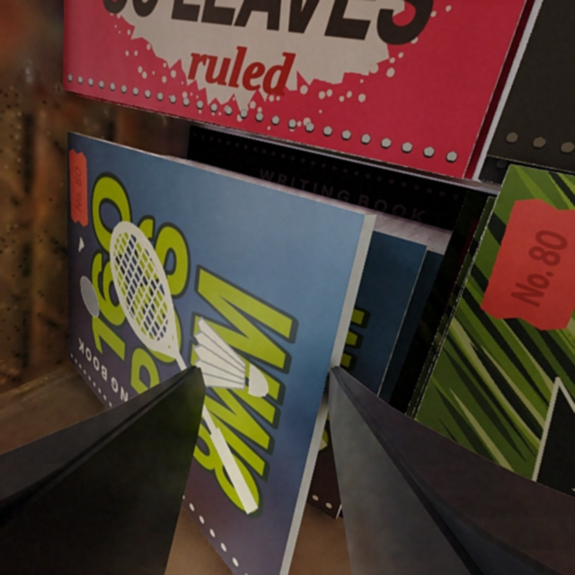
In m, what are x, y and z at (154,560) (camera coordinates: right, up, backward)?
(-0.026, -0.053, -0.076)

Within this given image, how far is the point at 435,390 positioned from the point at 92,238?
18.2 centimetres

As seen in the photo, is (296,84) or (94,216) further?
(94,216)

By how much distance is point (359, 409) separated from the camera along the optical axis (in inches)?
2.78

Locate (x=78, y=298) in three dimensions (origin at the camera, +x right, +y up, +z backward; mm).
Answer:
(-126, -7, -235)

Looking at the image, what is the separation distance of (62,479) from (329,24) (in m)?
0.153

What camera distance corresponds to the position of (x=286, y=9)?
0.143 m

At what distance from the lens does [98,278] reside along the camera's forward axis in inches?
8.24

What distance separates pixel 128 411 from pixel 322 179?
0.708 ft

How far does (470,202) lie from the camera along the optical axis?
0.466 ft

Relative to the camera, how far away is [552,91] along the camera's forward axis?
0.114m

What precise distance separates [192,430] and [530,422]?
11.4 centimetres

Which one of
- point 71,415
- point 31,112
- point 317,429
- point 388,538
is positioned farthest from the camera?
point 71,415

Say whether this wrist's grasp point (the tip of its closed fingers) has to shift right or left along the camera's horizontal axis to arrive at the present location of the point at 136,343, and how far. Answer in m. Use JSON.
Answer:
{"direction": "left", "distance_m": 0.066}

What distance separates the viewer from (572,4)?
0.108 meters

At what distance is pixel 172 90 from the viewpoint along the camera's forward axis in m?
0.173

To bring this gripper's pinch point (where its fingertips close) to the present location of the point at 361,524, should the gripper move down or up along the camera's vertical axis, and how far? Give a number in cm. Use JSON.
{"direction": "down", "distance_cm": 1.7}

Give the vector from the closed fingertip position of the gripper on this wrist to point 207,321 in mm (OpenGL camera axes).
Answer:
(-22, 13, -31)

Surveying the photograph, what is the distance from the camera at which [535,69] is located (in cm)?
11.4

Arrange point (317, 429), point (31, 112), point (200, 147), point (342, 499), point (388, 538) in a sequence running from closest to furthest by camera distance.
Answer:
point (388, 538) → point (342, 499) → point (317, 429) → point (31, 112) → point (200, 147)

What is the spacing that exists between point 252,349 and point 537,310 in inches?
3.65

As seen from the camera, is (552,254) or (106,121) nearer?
(552,254)

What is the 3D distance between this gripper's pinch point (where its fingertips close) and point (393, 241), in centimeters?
7.8

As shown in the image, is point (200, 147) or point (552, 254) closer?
point (552, 254)

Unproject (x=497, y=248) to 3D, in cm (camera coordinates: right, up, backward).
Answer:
(6.8, 1.3, -12.7)

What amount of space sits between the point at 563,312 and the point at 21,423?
0.259 m

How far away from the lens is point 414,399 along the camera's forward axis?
16.3 cm
